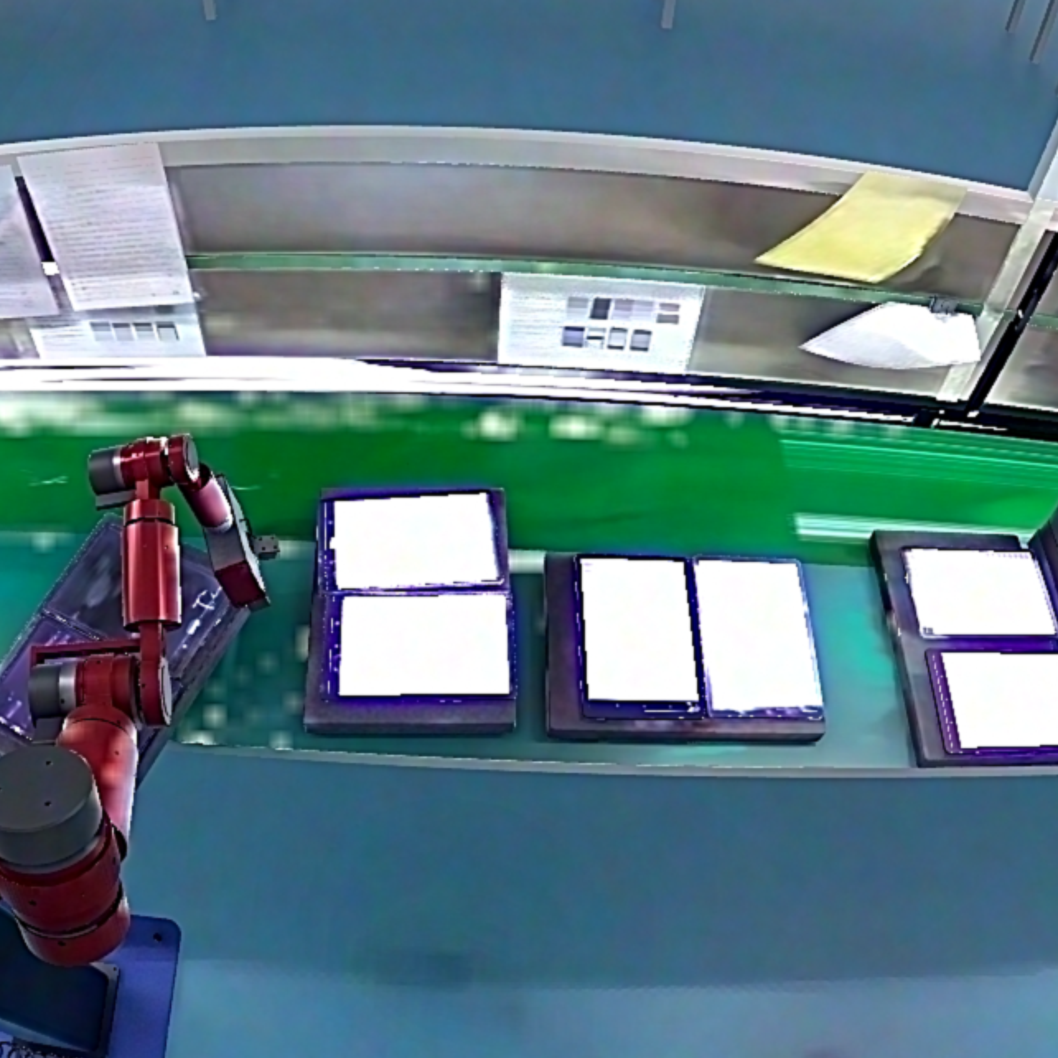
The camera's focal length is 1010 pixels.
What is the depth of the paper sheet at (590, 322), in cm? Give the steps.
True size ≈ 30.3 cm
Endpoints: (499, 317), (695, 328)
Size in pixels = sqrt((695 - 499)^2 + (328 - 317)^2) = 196 px
Depth = focal length * true size / size in pixels = 1010 * 30.3 / 196 = 156.1 cm
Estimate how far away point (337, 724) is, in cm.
129.8
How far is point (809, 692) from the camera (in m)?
1.287
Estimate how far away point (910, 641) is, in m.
1.334
